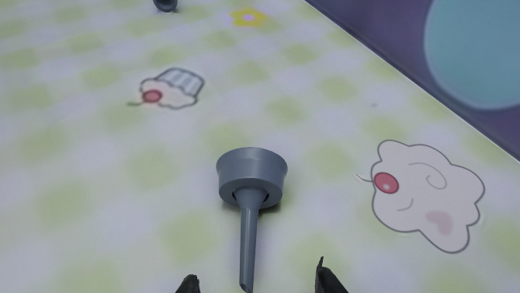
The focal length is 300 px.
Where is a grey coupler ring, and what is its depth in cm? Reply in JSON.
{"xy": [251, 170], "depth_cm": 13.1}
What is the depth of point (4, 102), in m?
0.191
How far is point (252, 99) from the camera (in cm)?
20.3
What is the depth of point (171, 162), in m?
0.171
